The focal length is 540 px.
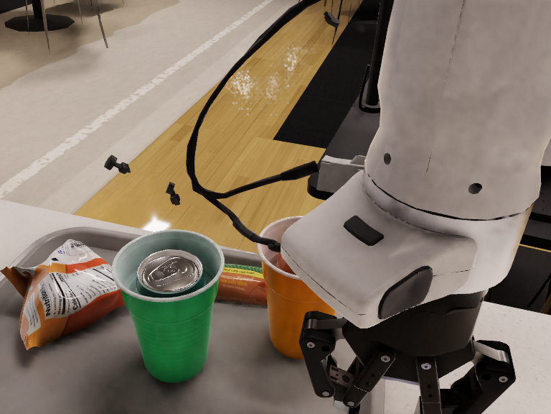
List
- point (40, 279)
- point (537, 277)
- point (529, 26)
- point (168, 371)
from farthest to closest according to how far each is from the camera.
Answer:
point (537, 277) > point (40, 279) > point (168, 371) > point (529, 26)

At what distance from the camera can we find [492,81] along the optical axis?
0.684 feet

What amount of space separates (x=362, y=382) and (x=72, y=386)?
27.5cm

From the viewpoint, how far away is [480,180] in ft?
0.77

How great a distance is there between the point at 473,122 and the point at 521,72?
2.6cm

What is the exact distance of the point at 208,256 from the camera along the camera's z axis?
0.48 meters

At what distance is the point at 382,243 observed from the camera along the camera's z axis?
25.2cm

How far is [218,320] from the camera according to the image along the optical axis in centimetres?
55.9

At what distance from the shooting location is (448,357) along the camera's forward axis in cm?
33.6

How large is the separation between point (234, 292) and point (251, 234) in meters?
0.23

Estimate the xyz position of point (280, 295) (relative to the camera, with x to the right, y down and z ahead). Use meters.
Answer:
(0.005, 0.078, 0.470)

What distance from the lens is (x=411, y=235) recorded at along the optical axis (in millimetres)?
252

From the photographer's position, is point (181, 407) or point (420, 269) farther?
point (181, 407)

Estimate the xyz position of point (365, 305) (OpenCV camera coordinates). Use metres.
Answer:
(0.039, 0.043, 0.234)

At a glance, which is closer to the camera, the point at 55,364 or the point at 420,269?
the point at 420,269

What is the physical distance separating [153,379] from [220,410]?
0.07 m

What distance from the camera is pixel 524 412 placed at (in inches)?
19.13
